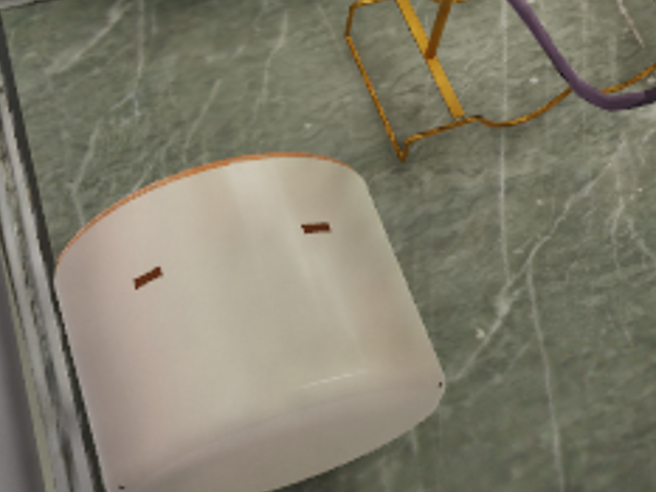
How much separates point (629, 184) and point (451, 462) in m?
0.314

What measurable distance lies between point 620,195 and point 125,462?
539 mm

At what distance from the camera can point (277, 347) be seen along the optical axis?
61.0 centimetres

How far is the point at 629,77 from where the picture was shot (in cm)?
100.8

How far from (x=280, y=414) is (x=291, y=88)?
0.456 metres

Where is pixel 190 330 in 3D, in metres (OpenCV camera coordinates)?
(-0.084, 0.051, 0.619)

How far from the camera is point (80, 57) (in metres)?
0.988

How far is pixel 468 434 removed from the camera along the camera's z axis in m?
0.855

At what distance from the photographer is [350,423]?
2.236 feet

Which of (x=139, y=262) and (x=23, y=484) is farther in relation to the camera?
(x=23, y=484)

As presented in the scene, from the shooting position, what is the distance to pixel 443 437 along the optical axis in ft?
2.798

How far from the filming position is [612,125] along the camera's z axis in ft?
3.230

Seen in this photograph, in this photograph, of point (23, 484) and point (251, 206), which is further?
point (23, 484)

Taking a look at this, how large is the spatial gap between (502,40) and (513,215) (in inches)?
7.52

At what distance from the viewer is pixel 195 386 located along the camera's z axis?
0.607 metres

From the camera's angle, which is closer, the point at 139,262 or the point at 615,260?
the point at 139,262

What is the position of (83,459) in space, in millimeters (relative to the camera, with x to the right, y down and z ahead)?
(-205, 179, 846)
